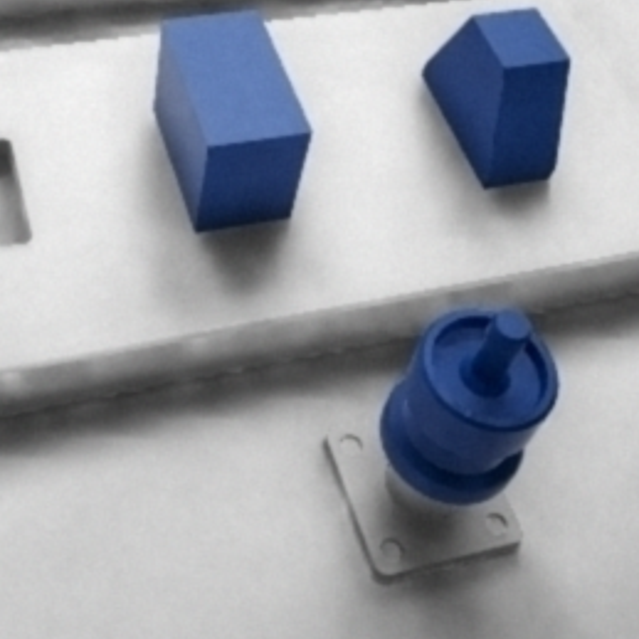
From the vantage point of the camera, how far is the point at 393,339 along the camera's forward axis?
0.142 m

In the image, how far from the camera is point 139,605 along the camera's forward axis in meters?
0.119

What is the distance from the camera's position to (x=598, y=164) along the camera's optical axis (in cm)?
15.5

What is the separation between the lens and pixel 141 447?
0.422 feet

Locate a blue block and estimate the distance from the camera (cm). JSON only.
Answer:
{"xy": [516, 141], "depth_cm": 14.4}

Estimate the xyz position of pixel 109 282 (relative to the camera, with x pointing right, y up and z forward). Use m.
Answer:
(-0.024, 0.004, 0.130)

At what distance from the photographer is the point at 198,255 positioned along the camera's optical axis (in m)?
0.134

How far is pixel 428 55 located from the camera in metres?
0.161

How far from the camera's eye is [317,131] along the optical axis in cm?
14.9

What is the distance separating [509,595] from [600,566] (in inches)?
0.45

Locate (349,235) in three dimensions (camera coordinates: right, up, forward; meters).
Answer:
(0.003, 0.010, 0.140)

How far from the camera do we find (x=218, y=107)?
0.126 metres
